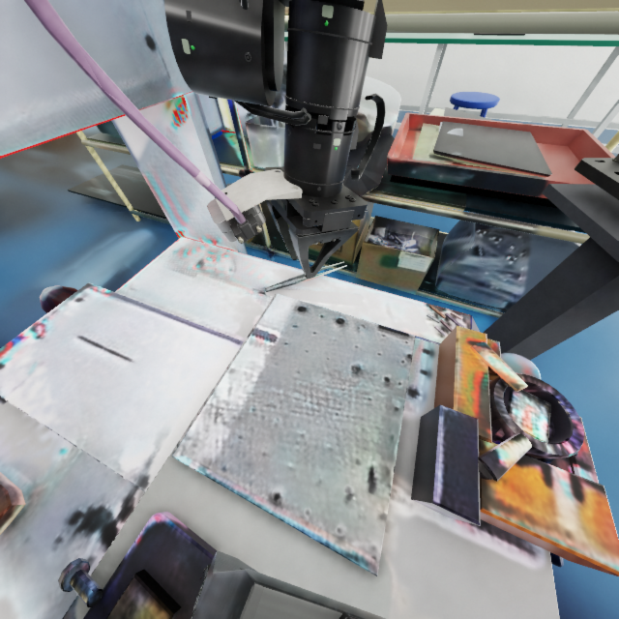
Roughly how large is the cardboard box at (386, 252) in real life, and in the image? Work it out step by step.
True size ~ 28.1 cm
Edge pixels: (361, 247), (432, 263)
Size in pixels = sqrt((432 - 361)**2 + (263 - 247)**2) = 73 px
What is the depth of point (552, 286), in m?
0.307
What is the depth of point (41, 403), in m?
0.210
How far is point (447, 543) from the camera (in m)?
0.129
